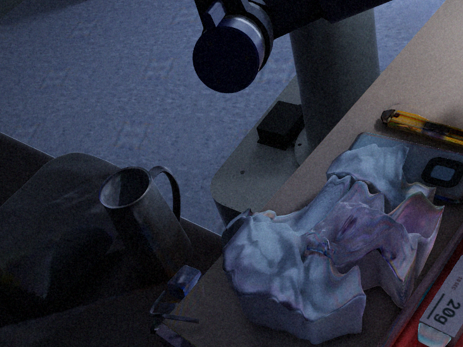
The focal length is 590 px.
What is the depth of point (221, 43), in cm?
55.4
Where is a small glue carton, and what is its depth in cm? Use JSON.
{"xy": [434, 335], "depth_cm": 59.2}
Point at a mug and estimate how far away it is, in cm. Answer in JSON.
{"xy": [159, 256], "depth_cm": 104.3}
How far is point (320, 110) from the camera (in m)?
1.216
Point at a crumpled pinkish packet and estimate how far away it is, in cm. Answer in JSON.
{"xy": [377, 254], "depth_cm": 61.8}
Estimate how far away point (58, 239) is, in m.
1.081
